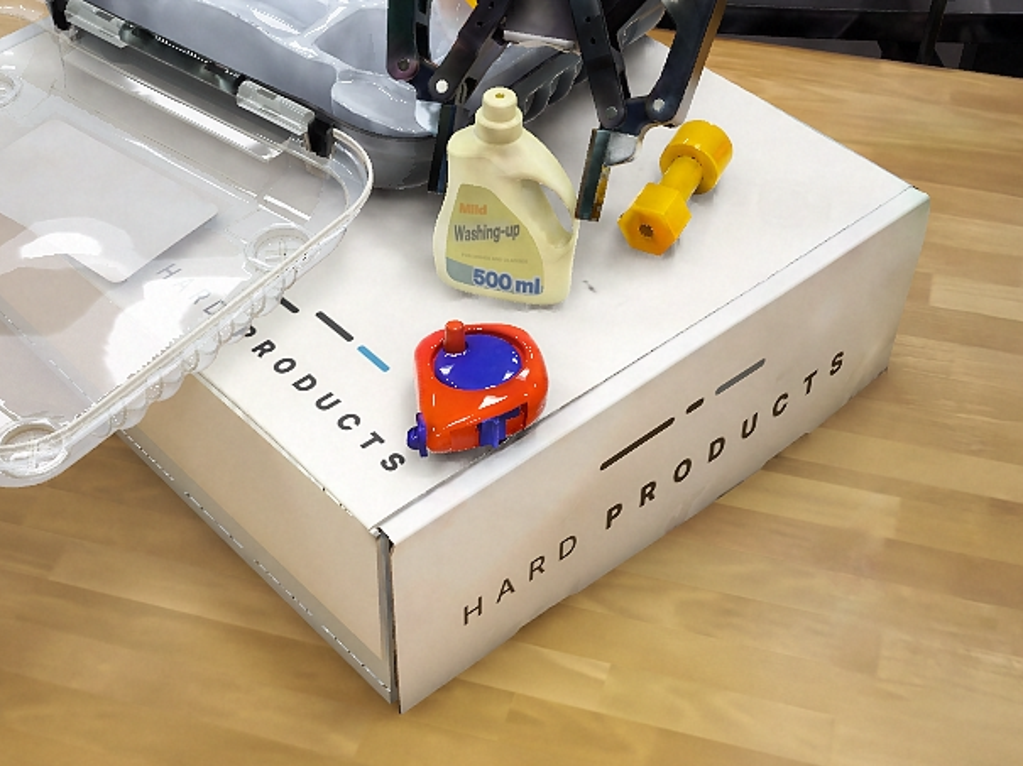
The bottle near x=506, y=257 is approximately 54 mm in width.
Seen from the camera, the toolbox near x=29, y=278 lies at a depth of 737 mm.
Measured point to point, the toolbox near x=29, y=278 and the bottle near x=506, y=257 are 216 mm apart.
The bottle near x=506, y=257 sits 699 mm from the camera.
